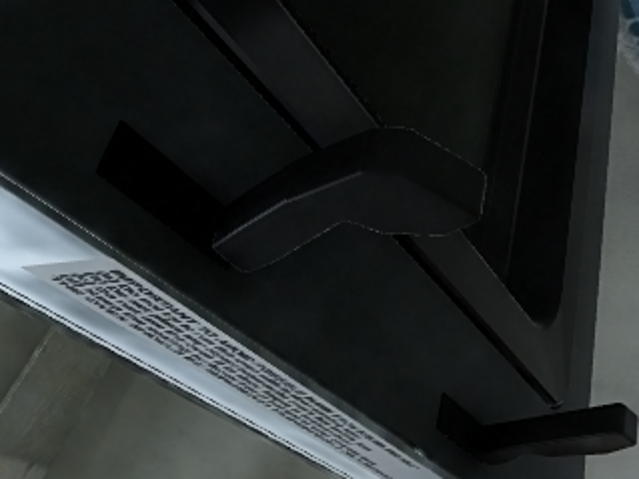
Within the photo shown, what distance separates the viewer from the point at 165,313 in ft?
0.36

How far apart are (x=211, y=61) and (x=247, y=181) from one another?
1.7cm

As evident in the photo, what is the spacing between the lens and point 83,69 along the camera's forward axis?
94 millimetres

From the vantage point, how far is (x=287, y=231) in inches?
3.79

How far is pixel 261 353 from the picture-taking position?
11.9 cm

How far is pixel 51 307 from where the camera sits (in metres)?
0.12

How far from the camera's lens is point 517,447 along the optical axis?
15.7cm

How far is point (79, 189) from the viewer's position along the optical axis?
0.09m

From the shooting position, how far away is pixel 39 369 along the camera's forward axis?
3.688 ft

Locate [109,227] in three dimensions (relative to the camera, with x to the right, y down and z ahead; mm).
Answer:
(-22, -1, 96)

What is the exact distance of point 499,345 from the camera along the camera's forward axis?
0.601ft

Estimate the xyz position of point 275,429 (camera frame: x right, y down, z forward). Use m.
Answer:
(-0.007, 0.035, 0.153)

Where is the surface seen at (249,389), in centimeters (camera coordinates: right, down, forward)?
(-1.0, 2.4, 13.3)
